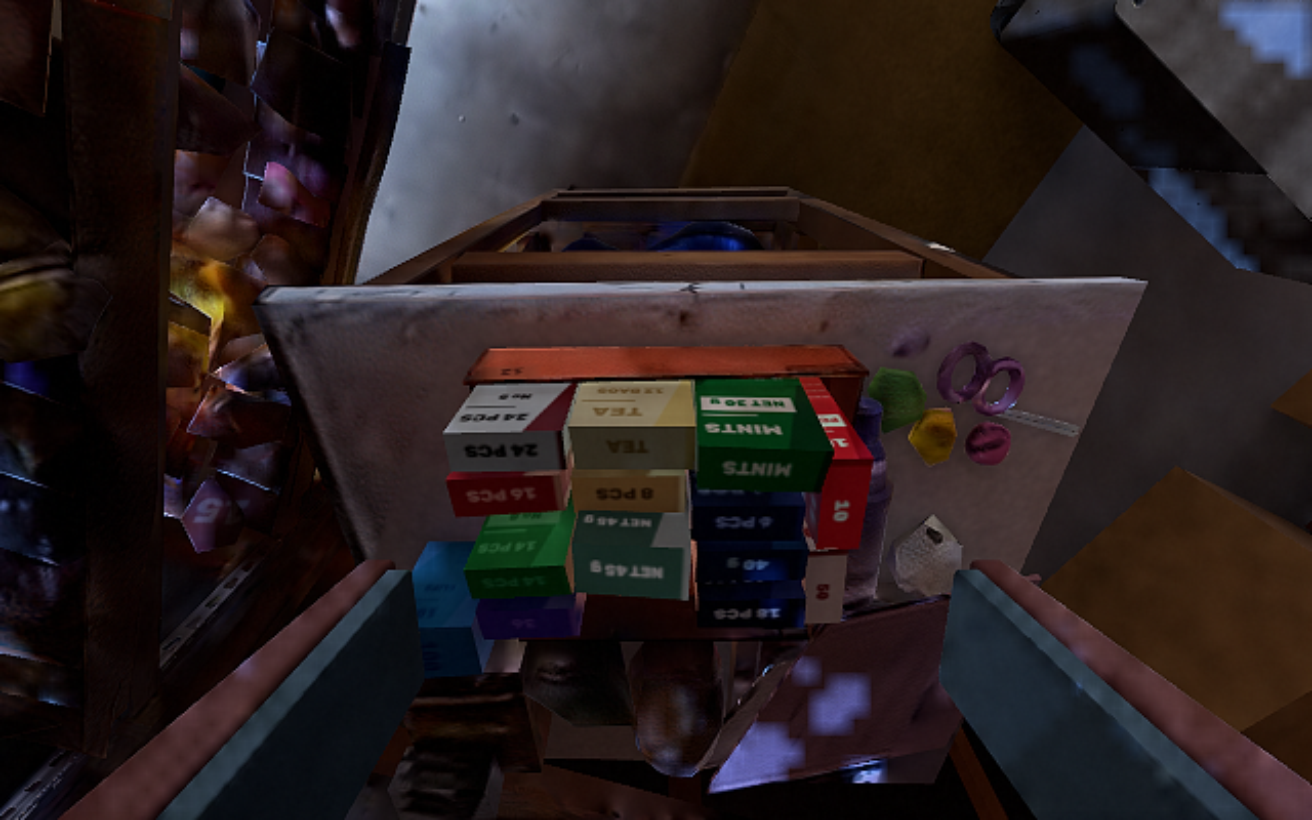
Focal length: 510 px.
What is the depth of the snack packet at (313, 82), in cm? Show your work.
Real span ≈ 8.3 cm
Edge pixels: (293, 124), (328, 55)
Span in pixels = sqrt((328 - 293)^2 + (124 - 55)^2) = 77 px
Distance from the camera = focal length * real span / span in pixels = 510 * 8.3 / 77 = 55.0 cm
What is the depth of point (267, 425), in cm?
73.4
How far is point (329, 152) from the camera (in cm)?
59.9
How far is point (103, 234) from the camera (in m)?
0.315
